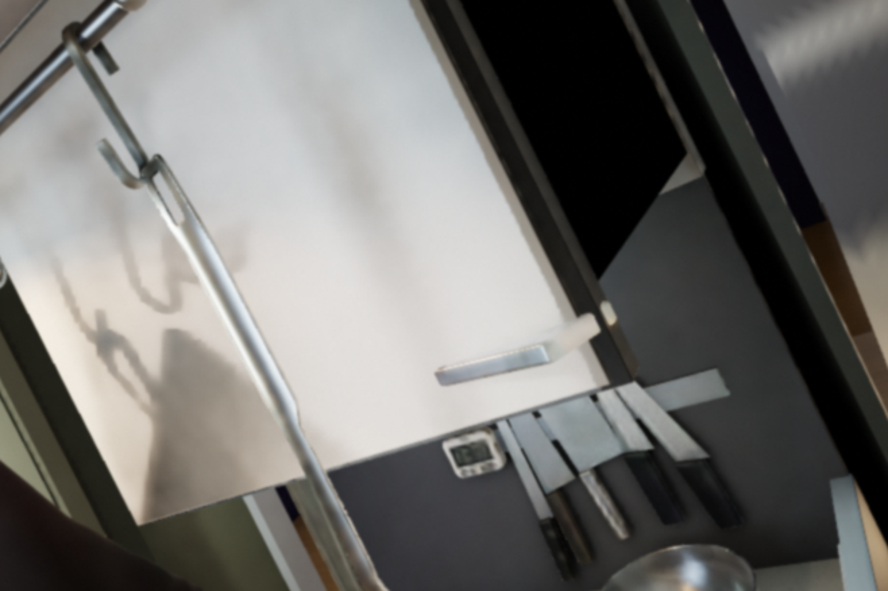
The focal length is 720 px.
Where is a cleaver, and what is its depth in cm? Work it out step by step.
Position in the image: (591, 432)
Opposite edges: (579, 476), (624, 448)
Apparent span = √((624 - 579)² + (476 - 448)²) = 53 px
True span ≈ 7.6 cm
Depth = focal length · true span / apparent span = 720 · 7.6 / 53 = 103.2 cm
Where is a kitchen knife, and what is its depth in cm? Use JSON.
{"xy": [640, 455], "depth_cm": 94.7}
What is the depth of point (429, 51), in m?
0.304
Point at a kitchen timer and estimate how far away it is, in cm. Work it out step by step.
Position in the image: (477, 455)
Opposite edges: (449, 460), (500, 445)
Apparent span = √((500 - 449)² + (460 - 445)²) = 53 px
True span ≈ 8.2 cm
Depth = focal length · true span / apparent span = 720 · 8.2 / 53 = 111.4 cm
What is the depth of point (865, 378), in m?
1.983
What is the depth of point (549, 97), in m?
0.416
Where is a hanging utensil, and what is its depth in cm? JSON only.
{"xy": [277, 401], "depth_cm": 30.3}
